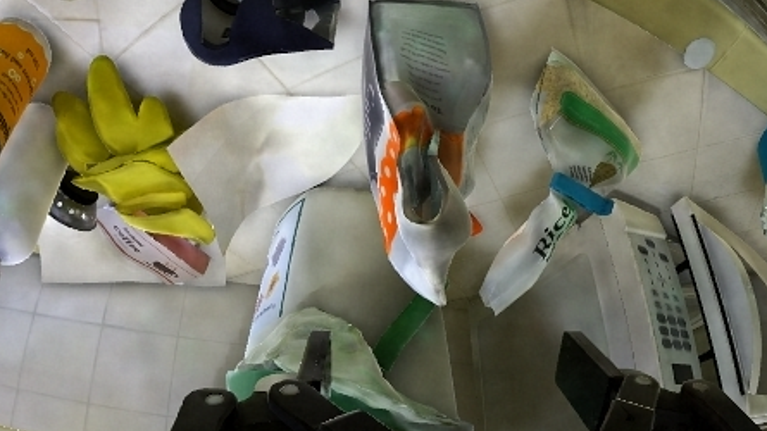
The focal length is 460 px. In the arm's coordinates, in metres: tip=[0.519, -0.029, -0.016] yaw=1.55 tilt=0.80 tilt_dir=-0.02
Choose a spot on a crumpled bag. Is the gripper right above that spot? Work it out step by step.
Crumpled bag: pixel (433, 50)
Where the gripper would land: (437, 234)
Offset right in the picture ≈ 0.007 m
Offset up in the picture ≈ 0.010 m
Picture right, in the arm's axes = (cos(yaw), sin(yaw)) = (cos(1.55), sin(1.55)) = (0.021, 1.000)
Picture up, in the arm's axes = (-sin(yaw), cos(yaw)) = (-1.000, 0.021)
Move = offset right × picture right + offset up × picture up = 0.007 × (0.021, 1.000) + 0.010 × (-1.000, 0.021) = (-0.010, 0.007) m
Target = tip + move = (0.519, -0.029) + (-0.010, 0.007) = (0.509, -0.022) m
Distance to move = √((-0.010)² + 0.007²) = 0.012 m
Lined up (within 0.02 m)? 0.012 < 0.02, so yes
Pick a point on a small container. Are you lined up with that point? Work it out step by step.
Small container: pixel (240, 38)
Where the gripper would land: (437, 234)
Offset right in the picture ≈ -0.104 m
Offset up in the picture ≈ 0.015 m
Picture right, in the arm's axes = (cos(yaw), sin(yaw)) = (cos(1.55), sin(1.55)) = (0.021, 1.000)
Picture up, in the arm's axes = (-sin(yaw), cos(yaw)) = (-1.000, 0.021)
Move = offset right × picture right + offset up × picture up = -0.104 × (0.021, 1.000) + 0.015 × (-1.000, 0.021) = (-0.017, -0.104) m
Target = tip + move = (0.519, -0.029) + (-0.017, -0.104) = (0.502, -0.133) m
Distance to move = √((-0.017)² + (-0.104)²) = 0.105 m
Lined up (within 0.02 m)? 0.105 ≥ 0.02, so no
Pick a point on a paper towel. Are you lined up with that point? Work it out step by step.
Paper towel: pixel (259, 171)
Where the gripper would land: (437, 234)
Offset right in the picture ≈ -0.129 m
Offset up in the picture ≈ -0.165 m, after correcting for the viewing angle (in raw pixels, the point is above the landing spot)
Picture right, in the arm's axes = (cos(yaw), sin(yaw)) = (cos(1.55), sin(1.55)) = (0.021, 1.000)
Picture up, in the arm's axes = (-sin(yaw), cos(yaw)) = (-1.000, 0.021)
Move = offset right × picture right + offset up × picture up = -0.129 × (0.021, 1.000) + (-0.165) × (-1.000, 0.021) = (0.162, -0.132) m
Target = tip + move = (0.519, -0.029) + (0.162, -0.132) = (0.681, -0.161) m
Distance to move = √(0.162² + (-0.132)²) = 0.209 m
Lined up (within 0.02 m)? 0.209 ≥ 0.02, so no
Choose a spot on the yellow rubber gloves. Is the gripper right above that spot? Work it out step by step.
Yellow rubber gloves: pixel (169, 200)
Where the gripper would land: (437, 234)
Offset right in the picture ≈ -0.218 m
Offset up in the picture ≈ -0.178 m, after correcting for the viewing angle (in raw pixels, the point is above the landing spot)
Picture right, in the arm's axes = (cos(yaw), sin(yaw)) = (cos(1.55), sin(1.55)) = (0.021, 1.000)
Picture up, in the arm's axes = (-sin(yaw), cos(yaw)) = (-1.000, 0.021)
Move = offset right × picture right + offset up × picture up = -0.218 × (0.021, 1.000) + (-0.178) × (-1.000, 0.021) = (0.173, -0.222) m
Target = tip + move = (0.519, -0.029) + (0.173, -0.222) = (0.692, -0.251) m
Distance to move = √(0.173² + (-0.222)²) = 0.281 m
Lined up (within 0.02 m)? 0.281 ≥ 0.02, so no
